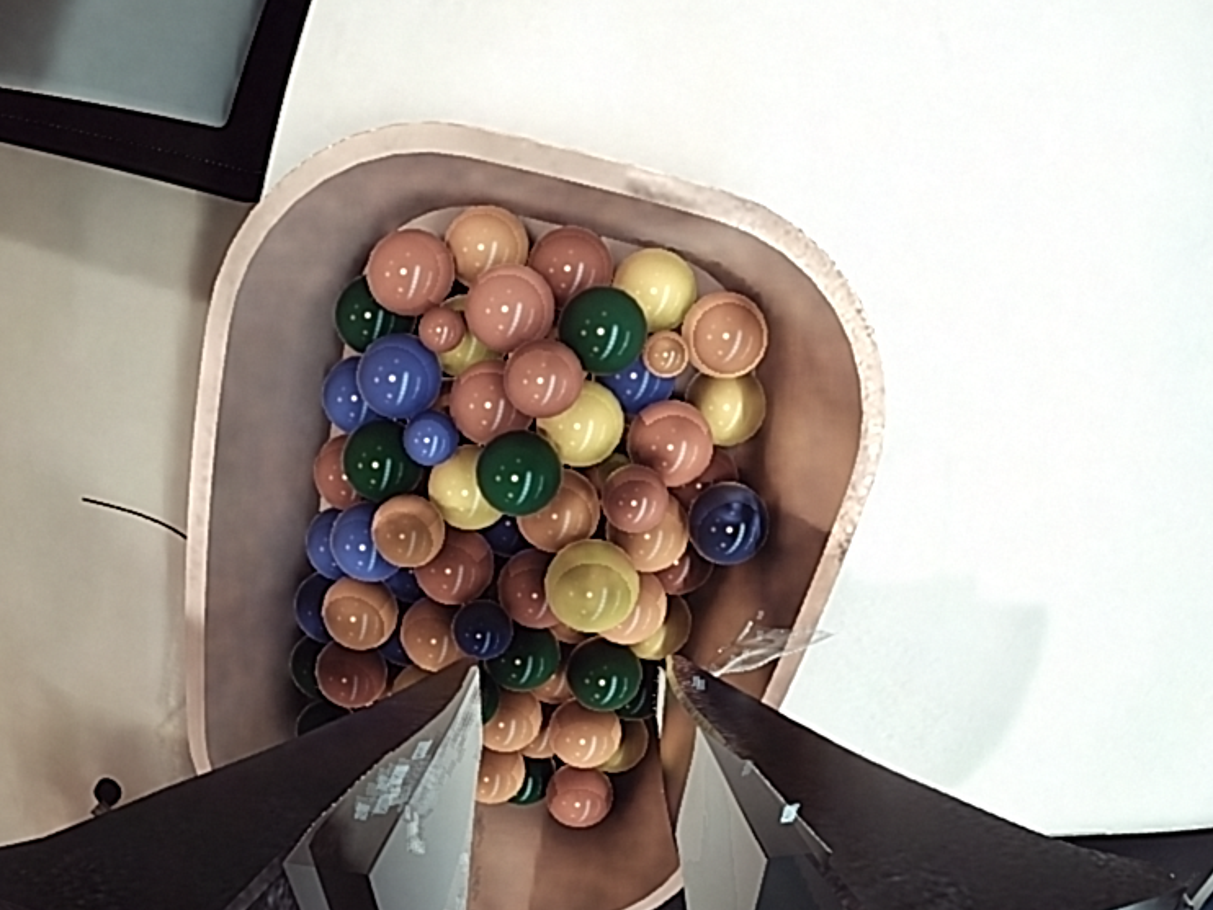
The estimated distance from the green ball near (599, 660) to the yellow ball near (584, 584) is 1.2 in.
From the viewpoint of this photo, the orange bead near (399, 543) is 5.4 in away.
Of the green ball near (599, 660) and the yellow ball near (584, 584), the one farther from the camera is the green ball.
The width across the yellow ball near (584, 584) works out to 0.7 in.
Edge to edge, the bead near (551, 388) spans 0.6 in.
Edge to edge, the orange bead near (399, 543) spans 0.6 in.
